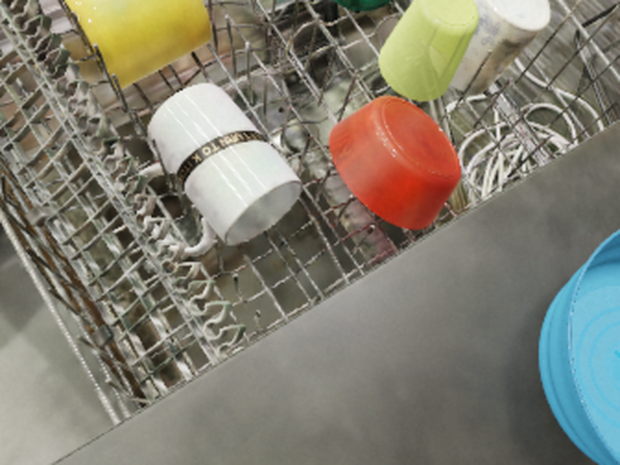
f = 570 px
gripper aperture needed for the red bowl near (406, 176)?

10.7 cm

What's the depth to the light green cup near (408, 65)?

52.4 cm

Between the red bowl near (406, 176) and the dishwasher dish rack near (310, 122), what's closest to the camera?

the red bowl

